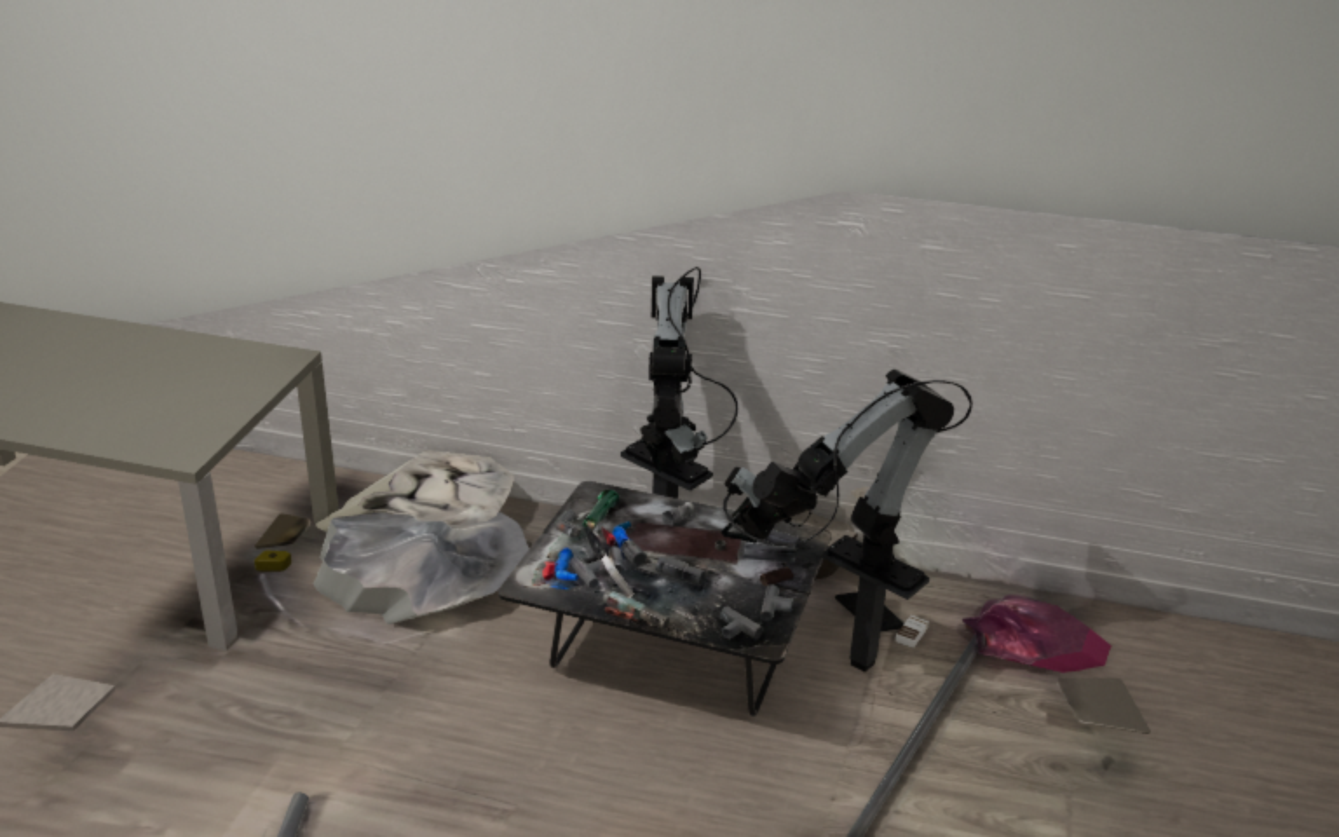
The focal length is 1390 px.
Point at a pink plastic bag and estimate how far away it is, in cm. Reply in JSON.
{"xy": [1057, 630], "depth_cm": 301.1}
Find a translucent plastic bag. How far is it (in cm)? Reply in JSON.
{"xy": [363, 579], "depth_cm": 303.6}
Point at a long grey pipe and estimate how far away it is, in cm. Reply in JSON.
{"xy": [881, 789], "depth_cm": 262.4}
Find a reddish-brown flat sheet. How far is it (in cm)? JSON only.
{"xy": [651, 532], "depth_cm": 294.2}
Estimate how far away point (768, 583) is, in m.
2.784
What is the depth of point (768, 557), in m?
2.855
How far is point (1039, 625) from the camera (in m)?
3.013
